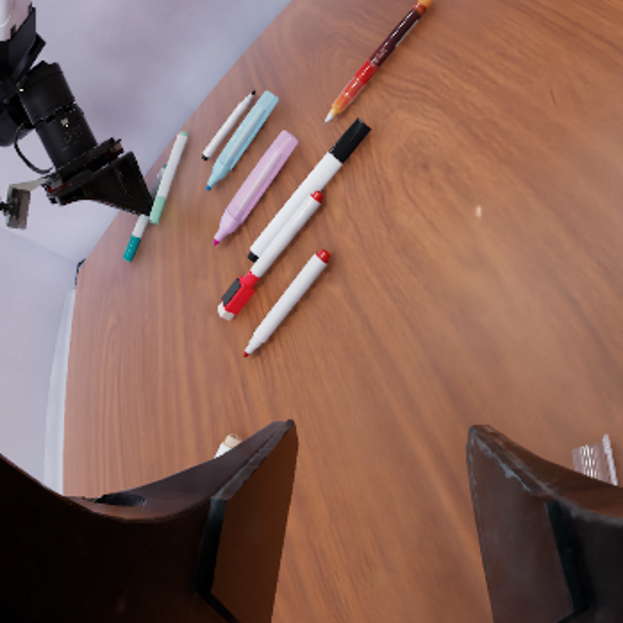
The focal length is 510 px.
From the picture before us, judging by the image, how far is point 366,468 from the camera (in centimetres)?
23.5

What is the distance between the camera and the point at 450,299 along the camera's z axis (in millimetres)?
230

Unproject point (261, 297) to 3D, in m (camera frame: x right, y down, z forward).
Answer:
(-0.034, -0.009, 0.345)

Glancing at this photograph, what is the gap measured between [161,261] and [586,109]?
1.362 ft

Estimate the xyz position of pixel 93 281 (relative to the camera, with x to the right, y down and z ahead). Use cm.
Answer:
(-30.6, -3.4, 67.0)

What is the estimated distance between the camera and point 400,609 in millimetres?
196

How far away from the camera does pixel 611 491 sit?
6.8 cm

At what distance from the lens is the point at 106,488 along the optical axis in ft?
1.444

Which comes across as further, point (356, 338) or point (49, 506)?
point (356, 338)

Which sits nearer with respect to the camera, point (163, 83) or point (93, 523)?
point (93, 523)

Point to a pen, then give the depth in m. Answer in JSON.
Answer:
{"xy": [359, 77], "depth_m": 0.332}

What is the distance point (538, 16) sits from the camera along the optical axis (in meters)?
0.236

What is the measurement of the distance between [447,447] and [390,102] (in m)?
0.222

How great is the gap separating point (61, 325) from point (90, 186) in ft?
1.061

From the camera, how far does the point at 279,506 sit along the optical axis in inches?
4.62

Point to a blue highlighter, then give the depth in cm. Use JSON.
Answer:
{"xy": [232, 147], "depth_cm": 43.6}

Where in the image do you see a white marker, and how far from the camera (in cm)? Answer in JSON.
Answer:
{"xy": [295, 202], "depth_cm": 33.3}

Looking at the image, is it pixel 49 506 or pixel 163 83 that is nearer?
pixel 49 506

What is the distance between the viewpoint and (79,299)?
2.293 feet

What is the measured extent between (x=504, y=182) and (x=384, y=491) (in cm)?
15.7

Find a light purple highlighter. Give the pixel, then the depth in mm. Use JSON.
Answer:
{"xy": [234, 213], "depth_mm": 388}
